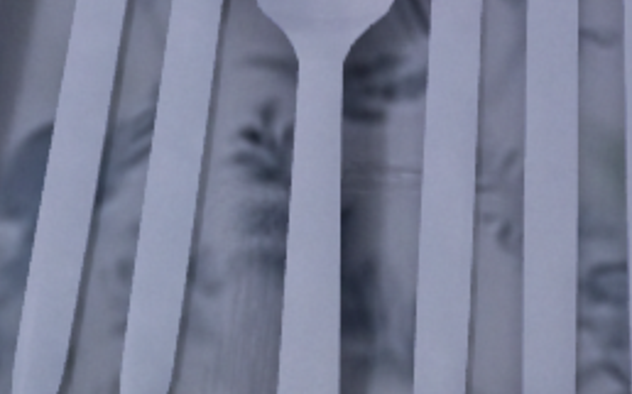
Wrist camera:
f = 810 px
**Question:** Tell me the distance from the viewpoint to the white plastic knife @ (552, 238). In cm, please.
**Answer:** About 15.3cm

**Question:** I need the actual distance from the spot at (567, 172) to the white plastic knife @ (552, 238), not the on-screen one. In cm, please.
**Answer:** About 1.4cm

**Question:** Which is the closer of the two, the spot at (297, 285) or the spot at (211, 59)?
**Answer:** The spot at (297, 285)

**Question:** quick q: the spot at (150, 338) under 26cm from the cam? Reply YES or NO.
**Answer:** YES

